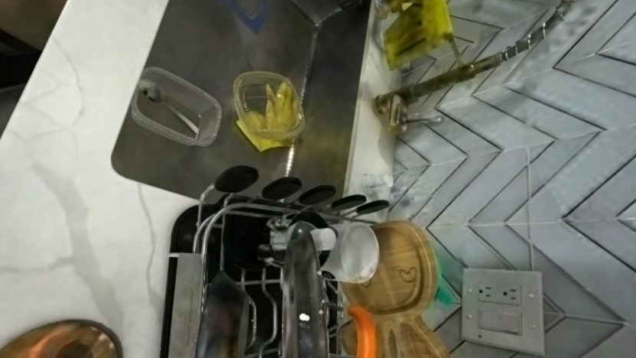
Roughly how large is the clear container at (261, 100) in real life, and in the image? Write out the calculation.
True size ~ 17.2 cm
Edges: (259, 71), (276, 139)
Size in pixels = sqrt((276 - 259)**2 + (139 - 71)**2) = 70 px
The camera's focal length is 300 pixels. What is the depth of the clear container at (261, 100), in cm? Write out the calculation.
Distance from the camera = focal length * true size / size in pixels = 300 * 17.2 / 70 = 73.7 cm
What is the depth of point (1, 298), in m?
0.275
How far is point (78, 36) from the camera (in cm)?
33.0
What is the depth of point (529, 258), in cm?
50.5
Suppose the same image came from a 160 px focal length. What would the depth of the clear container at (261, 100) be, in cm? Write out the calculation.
Distance from the camera = focal length * true size / size in pixels = 160 * 17.2 / 70 = 39.3 cm
